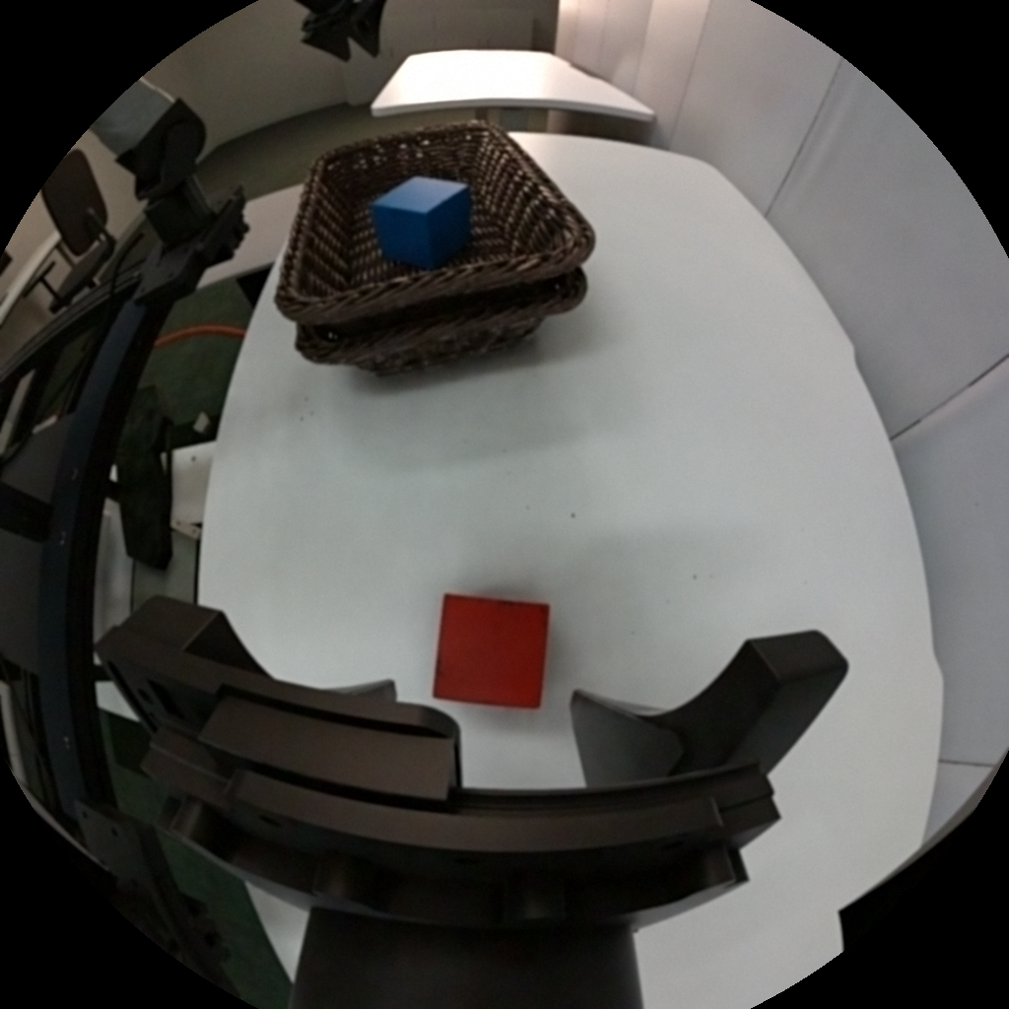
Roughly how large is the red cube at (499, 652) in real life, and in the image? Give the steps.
True size ≈ 4.9 cm
Edges: (437, 646), (545, 657)
Size in pixels = √((545 − 437)² + (657 − 646)²) = 109 px
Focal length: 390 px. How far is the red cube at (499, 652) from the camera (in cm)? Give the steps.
Distance = focal length × true size ÷ size in pixels = 390 × 4.9 ÷ 109 = 17.5 cm
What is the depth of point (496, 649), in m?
0.167
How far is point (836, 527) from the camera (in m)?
0.244
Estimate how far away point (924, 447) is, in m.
0.244
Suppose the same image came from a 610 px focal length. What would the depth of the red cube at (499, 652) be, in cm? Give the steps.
Distance = focal length × true size ÷ size in pixels = 610 × 4.9 ÷ 109 = 27.4 cm
